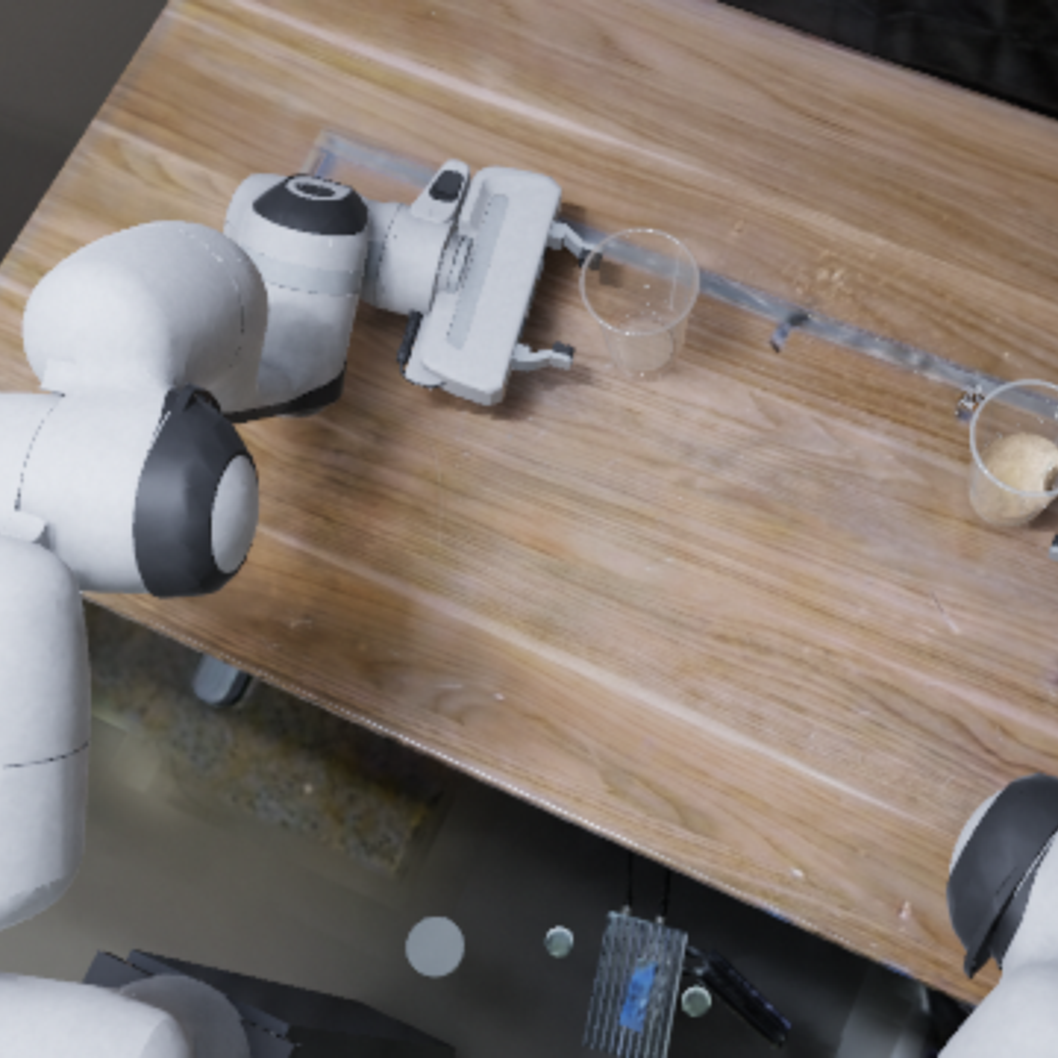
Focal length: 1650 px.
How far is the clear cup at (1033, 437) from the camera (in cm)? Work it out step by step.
Actual span ≈ 11.0 cm
Opposite edges: (1033, 379), (1033, 520)
Span in the image = 520 − 379 = 141 px
Distance = focal length × actual span / span in the image = 1650 × 11.0 / 141 = 128.7 cm
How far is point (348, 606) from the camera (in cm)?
135.4
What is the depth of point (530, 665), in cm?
133.0
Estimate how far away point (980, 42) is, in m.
1.43
